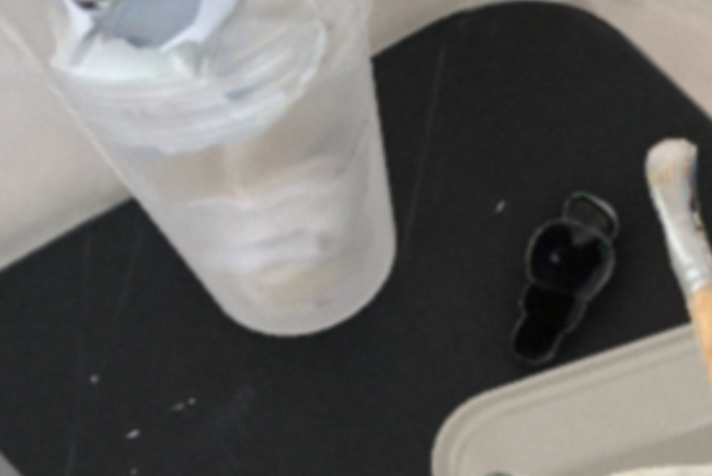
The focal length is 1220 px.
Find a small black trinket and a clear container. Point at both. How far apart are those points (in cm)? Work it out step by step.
Small black trinket: at (569, 281), depth ≈ 35.4 cm
Clear container: at (307, 189), depth ≈ 31.2 cm
Gap across the image ≈ 7.7 cm
Depth gap = 35.4 - 31.2 = 4.2 cm
Total distance = √(gap across the image² + depth gap²) = √(7.7² + 4.2²) = 8.8 cm
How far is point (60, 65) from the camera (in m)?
0.291
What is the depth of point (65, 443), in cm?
37.5
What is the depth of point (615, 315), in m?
0.362
